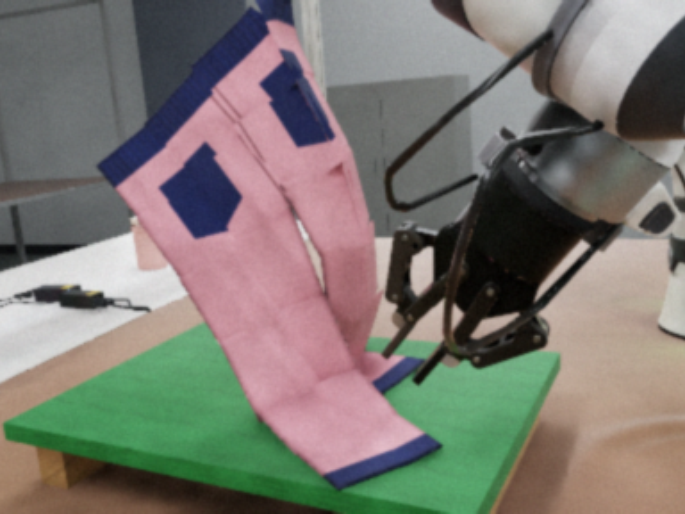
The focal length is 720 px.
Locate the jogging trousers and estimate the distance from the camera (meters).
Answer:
[216, 124], 0.728 meters

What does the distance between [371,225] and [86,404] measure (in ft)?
1.236

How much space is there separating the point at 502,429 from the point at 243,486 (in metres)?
0.240

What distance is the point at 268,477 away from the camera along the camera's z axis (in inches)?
24.01

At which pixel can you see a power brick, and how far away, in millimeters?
[72, 297], 1517 millimeters

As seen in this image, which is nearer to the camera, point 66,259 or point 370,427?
point 370,427

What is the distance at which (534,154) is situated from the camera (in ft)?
1.509

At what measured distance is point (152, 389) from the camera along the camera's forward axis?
0.820 meters

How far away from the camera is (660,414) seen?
848mm

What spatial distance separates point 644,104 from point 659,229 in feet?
0.605

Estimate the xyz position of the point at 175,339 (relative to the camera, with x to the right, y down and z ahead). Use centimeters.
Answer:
(-23.3, 11.6, 99.6)

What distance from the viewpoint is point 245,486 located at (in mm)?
624

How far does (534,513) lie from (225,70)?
517mm

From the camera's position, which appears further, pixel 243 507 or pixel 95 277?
pixel 95 277

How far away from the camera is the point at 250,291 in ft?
2.427

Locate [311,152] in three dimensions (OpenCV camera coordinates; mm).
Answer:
(-32, -105, 726)

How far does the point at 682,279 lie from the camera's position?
1.085m

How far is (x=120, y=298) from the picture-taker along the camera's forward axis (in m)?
1.554

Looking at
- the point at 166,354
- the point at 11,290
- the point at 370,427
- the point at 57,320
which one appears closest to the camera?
the point at 370,427
